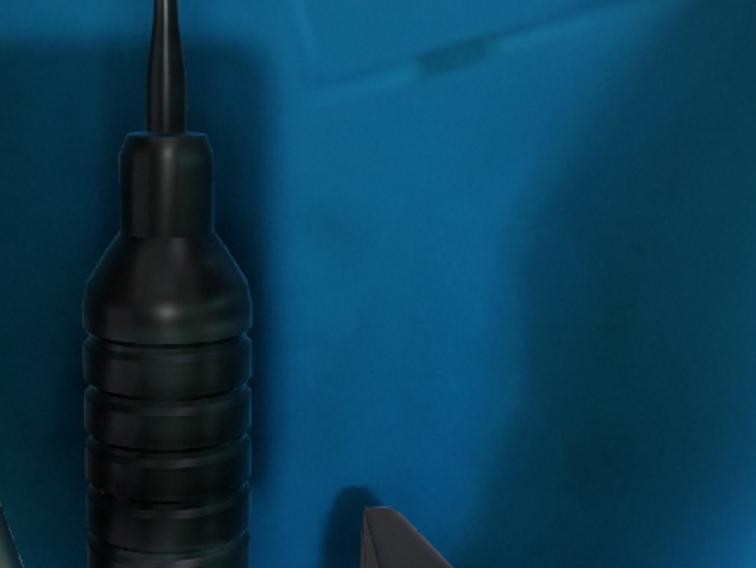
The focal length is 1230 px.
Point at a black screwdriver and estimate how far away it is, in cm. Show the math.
Location: (153, 295)
Edges: (82, 307), (251, 307)
Size in pixels = 251 - 82 = 169 px
Real size ≈ 1.5 cm
Distance from the camera = focal length × real size / size in pixels = 1230 × 1.5 / 169 = 10.9 cm
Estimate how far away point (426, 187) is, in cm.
11.8
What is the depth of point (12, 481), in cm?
12.5
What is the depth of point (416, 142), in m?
0.117
